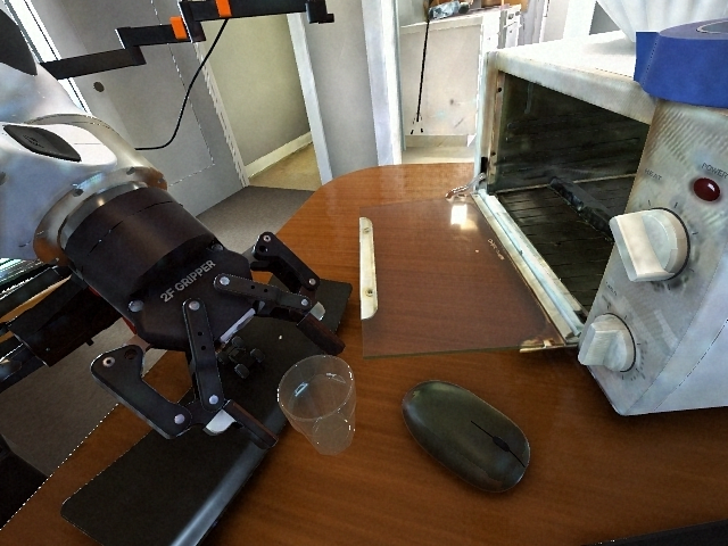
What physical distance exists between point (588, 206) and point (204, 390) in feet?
1.385

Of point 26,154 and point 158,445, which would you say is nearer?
point 26,154

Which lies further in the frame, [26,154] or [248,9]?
[248,9]

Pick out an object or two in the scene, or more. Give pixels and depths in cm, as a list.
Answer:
- clear cup [325, 418]: 21.2 cm
- dark computer mouse [463, 419]: 23.5 cm
- white mini oven [669, 254]: 16.6 cm

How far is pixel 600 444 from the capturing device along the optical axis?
236 mm

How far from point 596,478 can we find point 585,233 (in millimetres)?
263

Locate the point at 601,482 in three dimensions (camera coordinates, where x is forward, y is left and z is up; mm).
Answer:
(218, -149, -132)

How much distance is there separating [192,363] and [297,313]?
0.077m

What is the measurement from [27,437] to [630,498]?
1.724m

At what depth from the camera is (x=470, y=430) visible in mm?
229

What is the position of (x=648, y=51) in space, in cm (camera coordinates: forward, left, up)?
(18.1, -14.8, 11.5)

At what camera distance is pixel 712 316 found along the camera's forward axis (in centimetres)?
16.5

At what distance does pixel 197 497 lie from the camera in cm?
23.6

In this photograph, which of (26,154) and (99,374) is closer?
(26,154)

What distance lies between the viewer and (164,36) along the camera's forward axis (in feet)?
1.936

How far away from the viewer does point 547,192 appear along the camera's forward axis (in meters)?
0.478

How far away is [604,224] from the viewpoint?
36.7cm

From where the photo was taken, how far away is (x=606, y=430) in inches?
9.56
